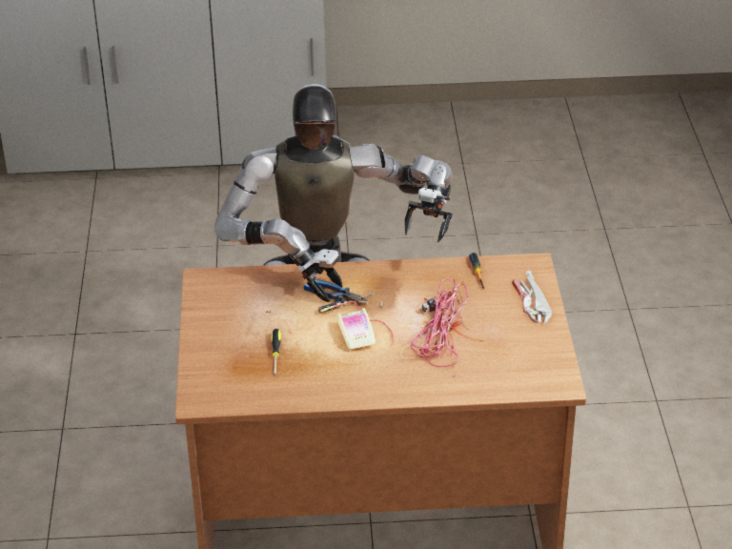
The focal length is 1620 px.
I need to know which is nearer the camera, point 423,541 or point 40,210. Point 423,541.
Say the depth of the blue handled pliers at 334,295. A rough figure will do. About 14 ft.
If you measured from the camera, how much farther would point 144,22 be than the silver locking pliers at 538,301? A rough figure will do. About 5 ft.
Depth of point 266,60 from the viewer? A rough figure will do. About 19 ft.
